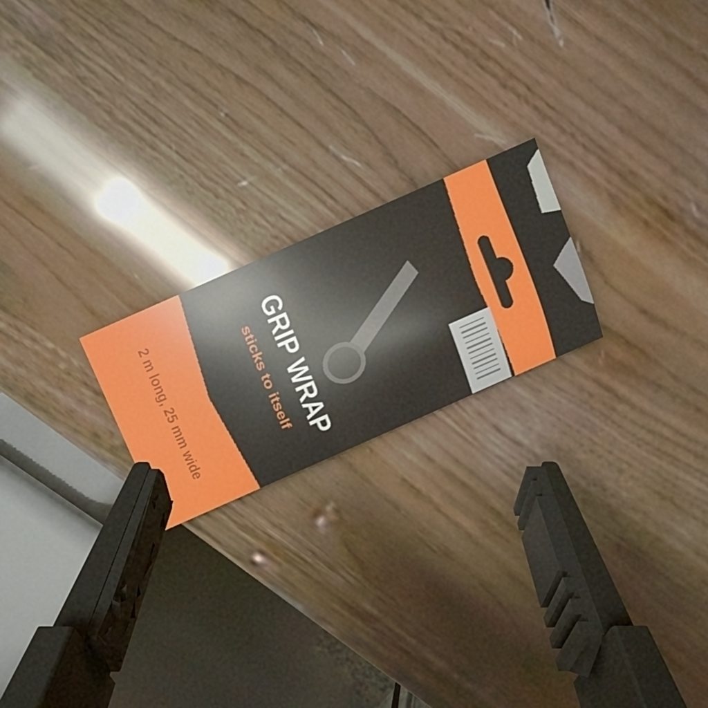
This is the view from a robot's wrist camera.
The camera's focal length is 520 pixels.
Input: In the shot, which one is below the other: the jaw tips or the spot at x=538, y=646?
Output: The spot at x=538, y=646.
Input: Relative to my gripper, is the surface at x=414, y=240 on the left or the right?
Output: right
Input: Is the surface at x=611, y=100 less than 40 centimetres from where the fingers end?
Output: Yes.
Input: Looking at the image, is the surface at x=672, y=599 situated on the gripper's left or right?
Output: right
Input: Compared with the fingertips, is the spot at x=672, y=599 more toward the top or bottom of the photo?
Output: Bottom.
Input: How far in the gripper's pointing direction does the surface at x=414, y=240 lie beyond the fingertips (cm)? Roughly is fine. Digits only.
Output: 12
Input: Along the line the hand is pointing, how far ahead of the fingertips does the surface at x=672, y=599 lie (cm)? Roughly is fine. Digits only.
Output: 4
